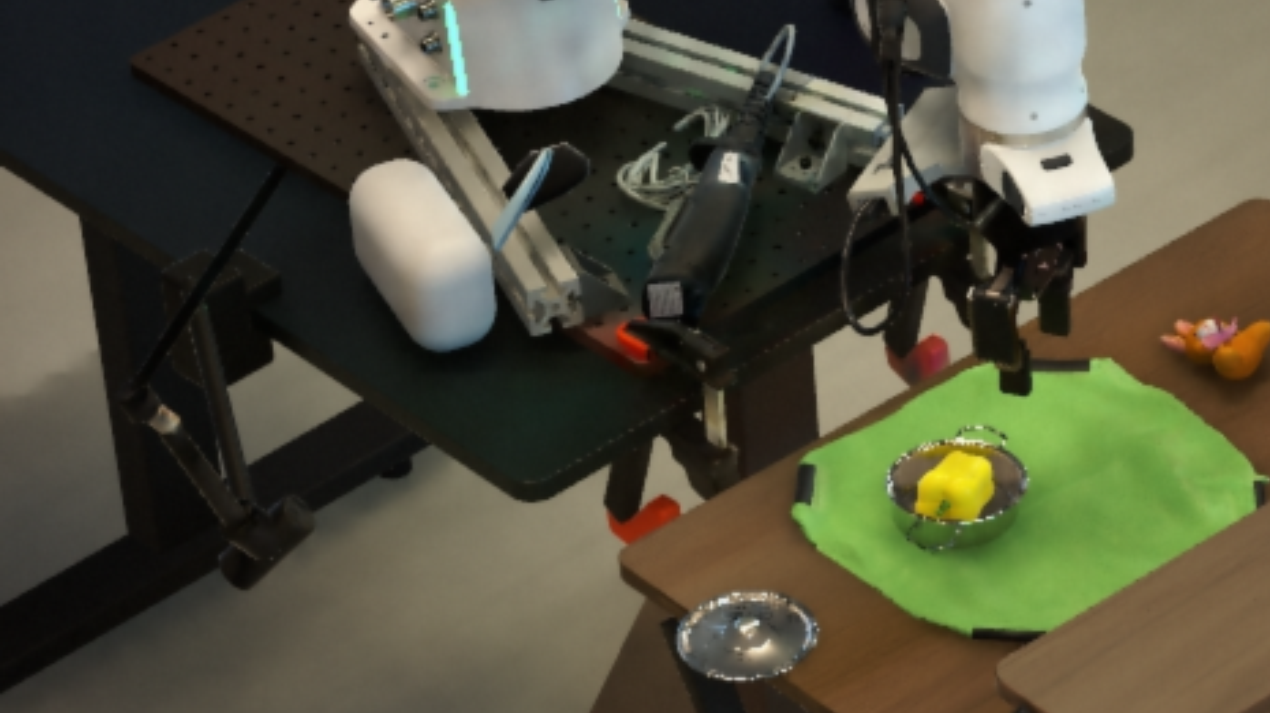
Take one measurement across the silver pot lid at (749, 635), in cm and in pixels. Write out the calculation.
Actual size ≈ 9.6 cm
Edges: (677, 635), (816, 635)
Size in pixels = 816 − 677 = 139 px
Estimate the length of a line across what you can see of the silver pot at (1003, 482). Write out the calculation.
Actual size ≈ 10.0 cm
Edges: (893, 519), (1023, 465)
Size in pixels = √((1023 − 893)² + (519 − 465)²) = 141 px
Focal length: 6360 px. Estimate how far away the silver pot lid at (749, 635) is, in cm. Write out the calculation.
Distance = focal length × actual size ÷ size in pixels = 6360 × 9.6 ÷ 139 = 439.3 cm
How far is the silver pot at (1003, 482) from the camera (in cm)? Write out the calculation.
Distance = focal length × actual size ÷ size in pixels = 6360 × 10.0 ÷ 141 = 451.1 cm
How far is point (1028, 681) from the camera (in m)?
4.10
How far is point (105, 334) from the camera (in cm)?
539.5
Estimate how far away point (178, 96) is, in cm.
486.4
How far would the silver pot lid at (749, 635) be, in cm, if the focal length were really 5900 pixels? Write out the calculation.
Distance = focal length × actual size ÷ size in pixels = 5900 × 9.6 ÷ 139 = 407.5 cm
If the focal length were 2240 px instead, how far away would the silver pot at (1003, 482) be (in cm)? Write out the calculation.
Distance = focal length × actual size ÷ size in pixels = 2240 × 10.0 ÷ 141 = 158.9 cm
